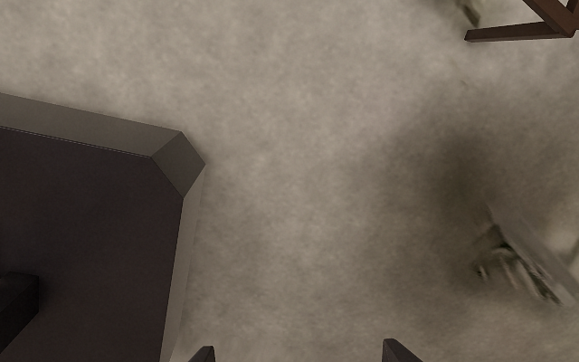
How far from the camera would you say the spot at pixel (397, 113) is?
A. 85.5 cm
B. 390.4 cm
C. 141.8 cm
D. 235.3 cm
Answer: A
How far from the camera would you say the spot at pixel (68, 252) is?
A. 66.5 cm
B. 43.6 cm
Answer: A
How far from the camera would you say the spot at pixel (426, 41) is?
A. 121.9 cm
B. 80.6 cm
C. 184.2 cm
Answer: B
